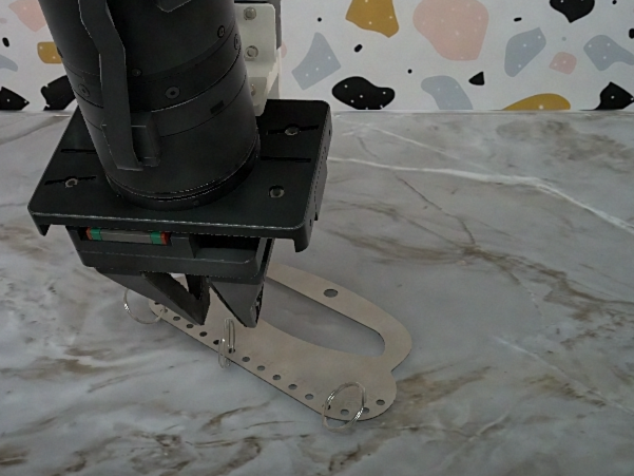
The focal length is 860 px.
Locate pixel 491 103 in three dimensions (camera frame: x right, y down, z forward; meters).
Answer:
(0.141, -0.109, 0.711)

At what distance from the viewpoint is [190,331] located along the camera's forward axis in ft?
1.406

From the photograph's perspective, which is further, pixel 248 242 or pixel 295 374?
pixel 295 374

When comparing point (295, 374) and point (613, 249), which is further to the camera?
point (613, 249)

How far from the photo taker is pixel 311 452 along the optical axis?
36.3 centimetres

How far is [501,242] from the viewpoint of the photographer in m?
0.504

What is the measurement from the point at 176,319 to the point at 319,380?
0.089 metres

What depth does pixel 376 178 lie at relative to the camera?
1.879 feet

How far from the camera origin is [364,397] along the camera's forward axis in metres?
0.367

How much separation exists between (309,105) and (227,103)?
0.056m

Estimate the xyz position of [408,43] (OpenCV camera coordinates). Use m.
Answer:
(0.073, -0.155, 0.689)

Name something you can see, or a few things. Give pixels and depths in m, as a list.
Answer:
- grey key holder (351, 379): 0.398 m

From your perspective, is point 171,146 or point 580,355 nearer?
point 171,146

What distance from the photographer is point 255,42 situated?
0.362 metres

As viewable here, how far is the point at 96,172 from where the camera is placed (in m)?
0.307

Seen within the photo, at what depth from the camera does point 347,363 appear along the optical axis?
40.8cm

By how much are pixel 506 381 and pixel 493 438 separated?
0.038 metres

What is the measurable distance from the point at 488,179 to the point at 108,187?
12.86 inches
